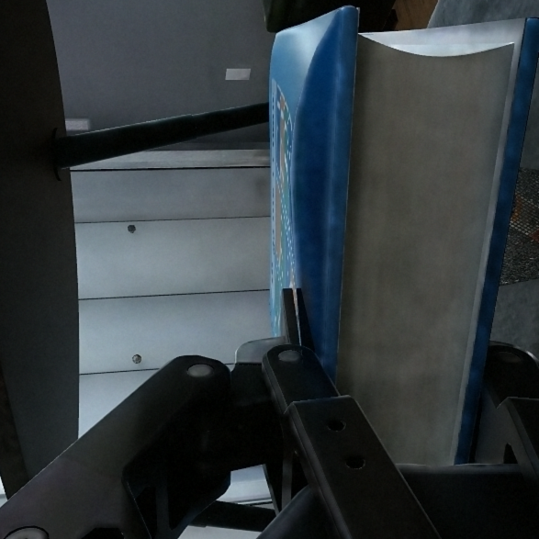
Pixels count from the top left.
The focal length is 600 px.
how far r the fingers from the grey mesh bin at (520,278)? From the fingertips, the distance to the grey mesh bin comes to 435 mm.
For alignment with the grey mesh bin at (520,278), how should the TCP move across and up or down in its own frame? Aligning the claw with the grey mesh bin at (520,278) in the gripper's frame takes 218 mm right and 124 mm down.
